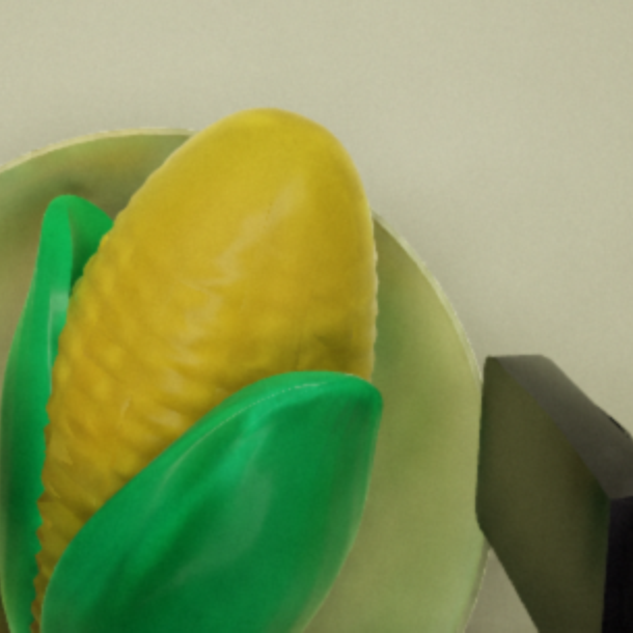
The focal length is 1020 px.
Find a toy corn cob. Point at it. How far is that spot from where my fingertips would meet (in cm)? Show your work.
Where the fingertips would meet: pixel (225, 419), depth ≈ 12.6 cm
Toy corn cob: pixel (200, 494), depth ≈ 10.3 cm
Forward = object depth - fingertip depth = 10.3 - 12.6 = -2.3 cm
Right of the fingertips ≈ -0.3 cm
Down from the fingertips ≈ 0.3 cm
Straight-line distance = sqrt(forward^2 + right^2 + down^2) = sqrt((-2.3)^2 + (-0.3)^2 + 0.3^2) = 2.3 cm
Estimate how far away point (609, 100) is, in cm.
18.8
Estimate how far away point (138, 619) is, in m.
0.105
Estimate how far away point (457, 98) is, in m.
0.184
